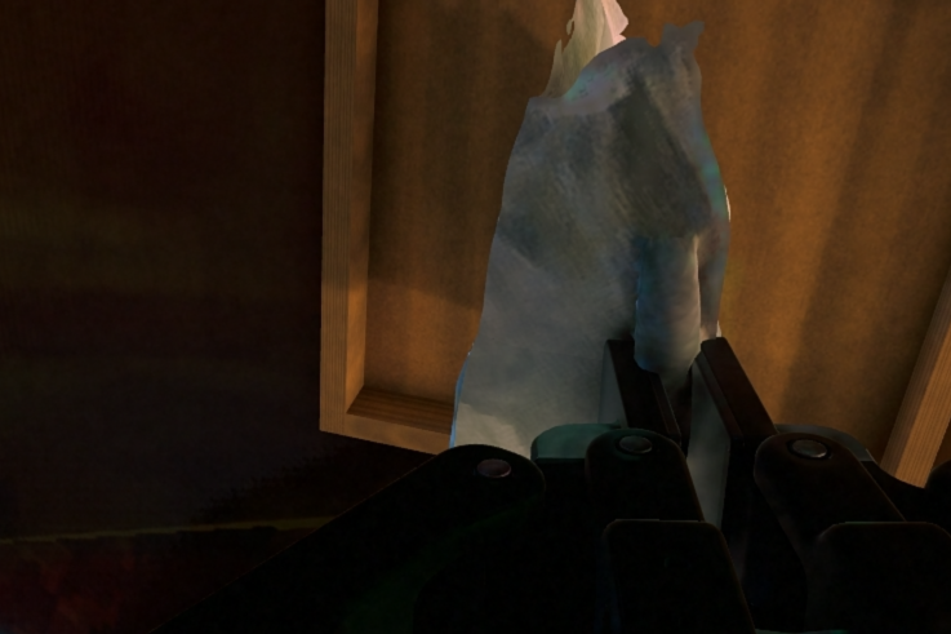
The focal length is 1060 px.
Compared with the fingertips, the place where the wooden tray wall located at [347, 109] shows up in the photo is higher.
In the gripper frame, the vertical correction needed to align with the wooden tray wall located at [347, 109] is 2.5cm up.
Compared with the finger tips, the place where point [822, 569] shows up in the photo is lower.
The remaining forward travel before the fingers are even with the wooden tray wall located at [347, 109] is 11.4cm.
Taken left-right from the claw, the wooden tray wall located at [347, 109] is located 6.4cm left.
